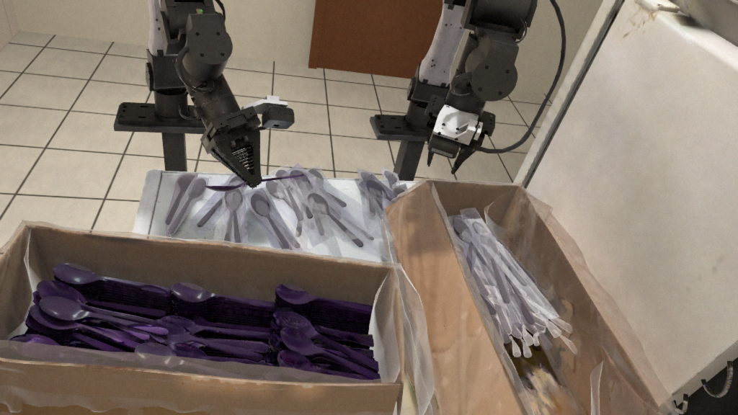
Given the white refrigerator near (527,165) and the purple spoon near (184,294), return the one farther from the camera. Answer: white refrigerator
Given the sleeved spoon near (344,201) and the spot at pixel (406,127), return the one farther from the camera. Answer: spot at pixel (406,127)
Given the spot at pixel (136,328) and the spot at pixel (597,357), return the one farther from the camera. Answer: spot at pixel (597,357)
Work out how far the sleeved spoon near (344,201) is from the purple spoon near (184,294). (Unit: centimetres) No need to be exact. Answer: 39
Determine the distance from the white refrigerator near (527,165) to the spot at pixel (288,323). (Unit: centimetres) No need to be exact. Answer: 64
